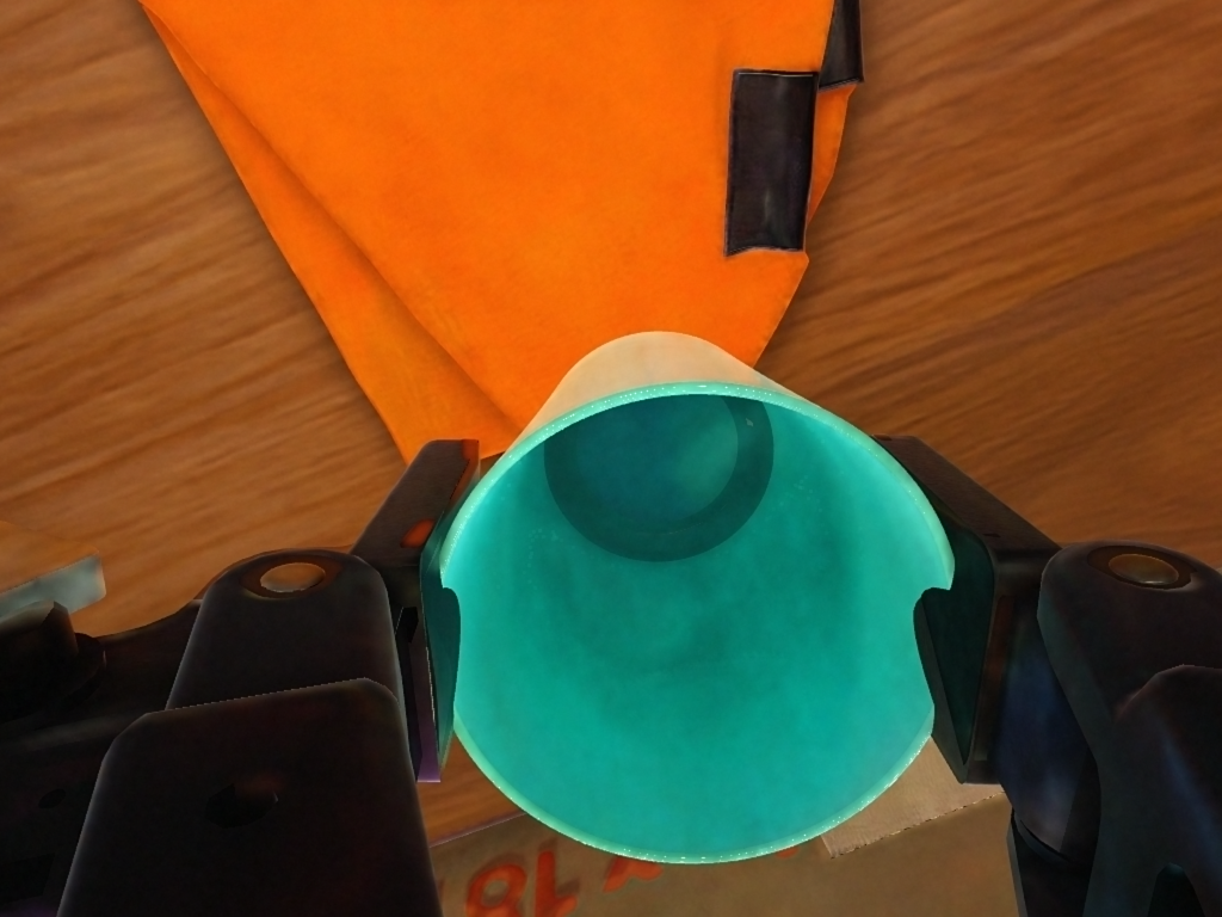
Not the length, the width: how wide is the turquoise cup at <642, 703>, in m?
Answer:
about 0.050 m
